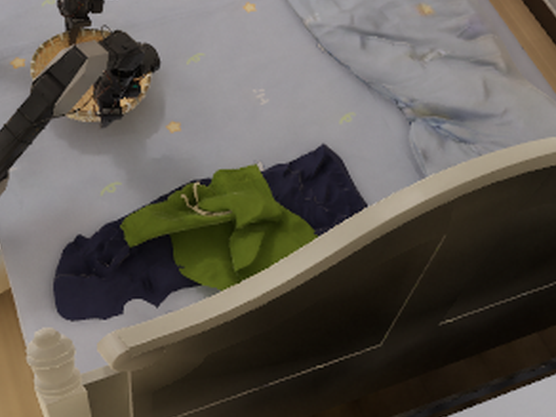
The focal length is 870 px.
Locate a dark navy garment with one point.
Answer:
[98, 263]

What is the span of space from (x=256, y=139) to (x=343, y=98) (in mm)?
270

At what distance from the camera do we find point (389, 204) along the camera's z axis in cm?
126.0

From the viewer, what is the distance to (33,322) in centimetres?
178.8

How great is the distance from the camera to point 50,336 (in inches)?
44.52

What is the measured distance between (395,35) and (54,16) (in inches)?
35.53

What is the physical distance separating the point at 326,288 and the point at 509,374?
114.2cm

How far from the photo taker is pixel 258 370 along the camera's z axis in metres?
1.628

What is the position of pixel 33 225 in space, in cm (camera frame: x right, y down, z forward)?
(-54.4, 3.8, 190.8)

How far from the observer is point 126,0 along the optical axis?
90.60 inches

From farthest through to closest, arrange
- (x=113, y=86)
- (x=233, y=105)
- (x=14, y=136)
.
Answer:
(x=233, y=105) > (x=113, y=86) > (x=14, y=136)

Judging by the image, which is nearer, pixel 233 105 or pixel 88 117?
pixel 88 117

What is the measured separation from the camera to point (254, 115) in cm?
215.0

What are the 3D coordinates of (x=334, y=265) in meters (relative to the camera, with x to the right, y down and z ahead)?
(0.086, 0.088, 1.327)

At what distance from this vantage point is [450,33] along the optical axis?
7.669ft

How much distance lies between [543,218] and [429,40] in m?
0.922

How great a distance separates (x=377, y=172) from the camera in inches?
82.81

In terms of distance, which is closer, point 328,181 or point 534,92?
point 328,181
